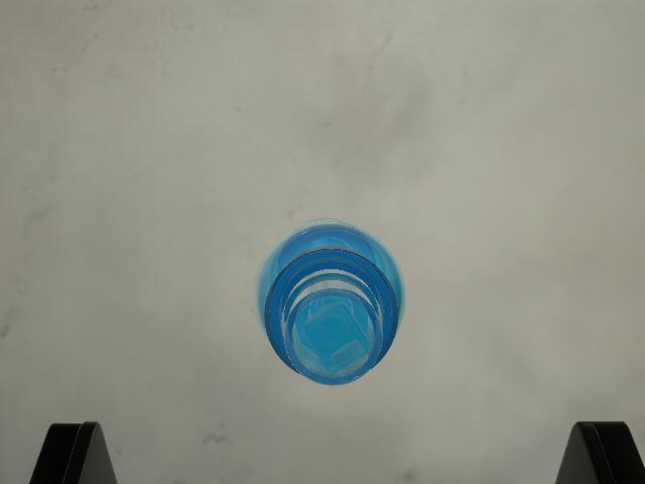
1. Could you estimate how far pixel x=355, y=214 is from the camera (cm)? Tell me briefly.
It's roughly 22.5 cm from the lens.
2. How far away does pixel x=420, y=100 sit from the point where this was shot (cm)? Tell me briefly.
That's 22.4 cm.
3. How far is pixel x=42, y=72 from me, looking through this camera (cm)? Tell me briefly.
Somewhere near 22.3 cm.
